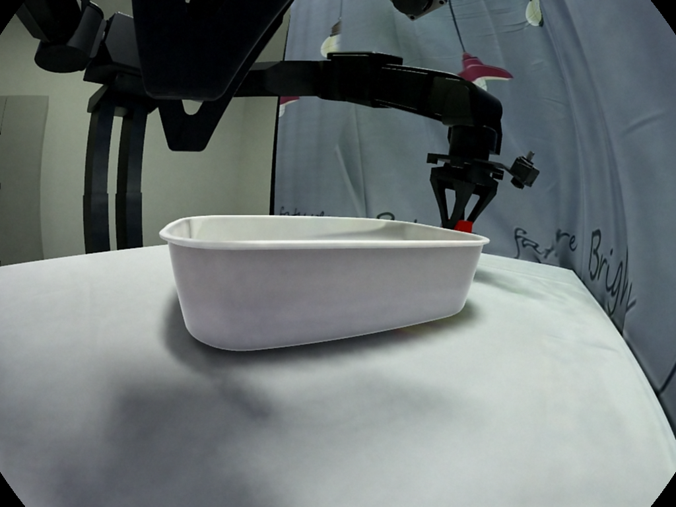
1. How far back from the lens is the white plastic box seen at (338, 294)? Give it in millimetres. Format: JSON
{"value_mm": 153}
2. Out of the spot at pixel (100, 74) and the spot at pixel (307, 333), which one is the farther away? Format: JSON
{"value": "spot at pixel (100, 74)"}
3. What's the range from the camera to the spot at pixel (461, 130)? Give it in millimetres. Format: JSON
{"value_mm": 307}
4. What is the distance between the camera and the spot at pixel (283, 280)? Give it in millimetres. Format: JSON
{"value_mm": 136}
